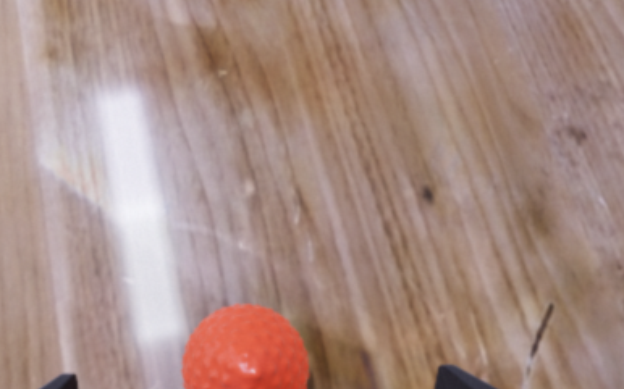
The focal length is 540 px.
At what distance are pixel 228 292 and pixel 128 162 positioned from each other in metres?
0.065

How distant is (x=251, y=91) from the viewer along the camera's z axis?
22.1 cm

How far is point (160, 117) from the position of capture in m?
0.212

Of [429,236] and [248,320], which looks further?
[429,236]

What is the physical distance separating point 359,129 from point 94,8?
0.405ft

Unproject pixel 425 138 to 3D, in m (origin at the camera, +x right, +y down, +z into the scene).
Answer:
(0.044, -0.022, 0.225)

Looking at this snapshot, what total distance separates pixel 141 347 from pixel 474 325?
120 mm

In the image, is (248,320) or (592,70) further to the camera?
(592,70)

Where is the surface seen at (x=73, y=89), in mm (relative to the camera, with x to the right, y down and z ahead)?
(-97, -43, 211)

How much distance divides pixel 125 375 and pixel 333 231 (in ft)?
0.304

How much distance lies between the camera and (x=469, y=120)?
23.0 cm

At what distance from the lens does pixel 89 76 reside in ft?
0.702

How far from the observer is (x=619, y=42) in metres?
0.250

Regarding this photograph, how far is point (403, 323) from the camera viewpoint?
7.84 inches

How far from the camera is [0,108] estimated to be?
0.204 meters

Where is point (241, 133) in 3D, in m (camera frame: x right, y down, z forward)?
(-0.029, -0.024, 0.215)

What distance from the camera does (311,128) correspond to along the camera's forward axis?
219 millimetres

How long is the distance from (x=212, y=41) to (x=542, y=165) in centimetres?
14.1

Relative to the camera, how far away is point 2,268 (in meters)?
0.185

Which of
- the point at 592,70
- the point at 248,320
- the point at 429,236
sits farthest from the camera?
the point at 592,70

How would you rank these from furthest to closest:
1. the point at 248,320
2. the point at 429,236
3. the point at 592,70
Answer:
1. the point at 592,70
2. the point at 429,236
3. the point at 248,320
